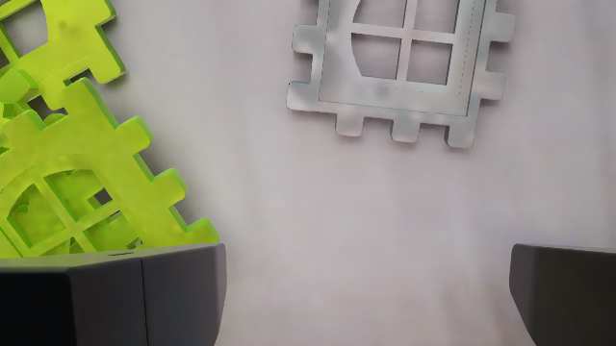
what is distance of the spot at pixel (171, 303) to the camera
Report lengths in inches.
4.1
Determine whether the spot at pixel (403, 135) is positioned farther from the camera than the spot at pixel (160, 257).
yes
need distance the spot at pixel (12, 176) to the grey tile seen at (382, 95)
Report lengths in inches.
3.5
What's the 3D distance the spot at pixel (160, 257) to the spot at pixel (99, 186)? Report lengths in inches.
2.7
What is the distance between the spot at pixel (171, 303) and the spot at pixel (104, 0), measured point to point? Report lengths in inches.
3.7
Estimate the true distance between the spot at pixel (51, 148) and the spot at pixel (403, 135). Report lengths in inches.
3.3
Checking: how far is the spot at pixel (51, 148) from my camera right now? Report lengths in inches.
6.0
